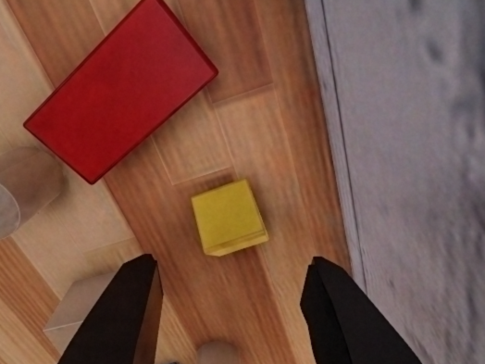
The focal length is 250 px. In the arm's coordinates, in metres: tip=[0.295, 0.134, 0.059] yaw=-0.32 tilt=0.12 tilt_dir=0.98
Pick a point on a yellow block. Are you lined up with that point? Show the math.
Yellow block: pixel (228, 207)
Spot straight below the gripper: (228, 239)
Gap right in the image ≈ 0.000 m
Gap up in the image ≈ 0.010 m
Image right, in the arm's axes = (cos(yaw), sin(yaw)) = (cos(-0.32), sin(-0.32)) = (0.949, -0.315)
Image up, in the arm's axes = (-sin(yaw), cos(yaw)) = (0.315, 0.949)
Move = gap right × image right + gap up × image up = 0.000 × (0.949, -0.315) + 0.010 × (0.315, 0.949) = (0.003, 0.009) m
Goal = tip + move = (0.295, 0.134) + (0.003, 0.009) = (0.298, 0.143) m
Length of the move = √(0.003² + 0.009²) = 0.009 m
Lined up (within 0.02 m)? 0.009 < 0.02, so yes
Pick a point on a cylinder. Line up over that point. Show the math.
Cylinder: pixel (6, 200)
Spot straight below the gripper: (228, 239)
Gap right in the image ≈ -0.081 m
Gap up in the image ≈ 0.028 m
Image right, in the arm's axes = (cos(yaw), sin(yaw)) = (cos(-0.32), sin(-0.32)) = (0.949, -0.315)
Image up, in the arm's axes = (-sin(yaw), cos(yaw)) = (0.315, 0.949)
Move = gap right × image right + gap up × image up = -0.081 × (0.949, -0.315) + 0.028 × (0.315, 0.949) = (-0.068, 0.052) m
Goal = tip + move = (0.295, 0.134) + (-0.068, 0.052) = (0.227, 0.186) m
Length of the move = √((-0.068)² + 0.052²) = 0.086 m
Lined up already (within 0.02 m)? 0.086 ≥ 0.02, so no
